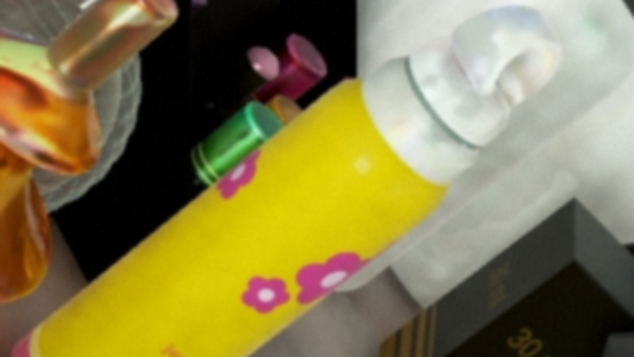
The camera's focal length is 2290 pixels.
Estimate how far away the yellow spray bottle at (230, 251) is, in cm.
67.5
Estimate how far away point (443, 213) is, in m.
0.896
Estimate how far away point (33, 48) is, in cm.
62.7
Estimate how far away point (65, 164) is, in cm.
62.6
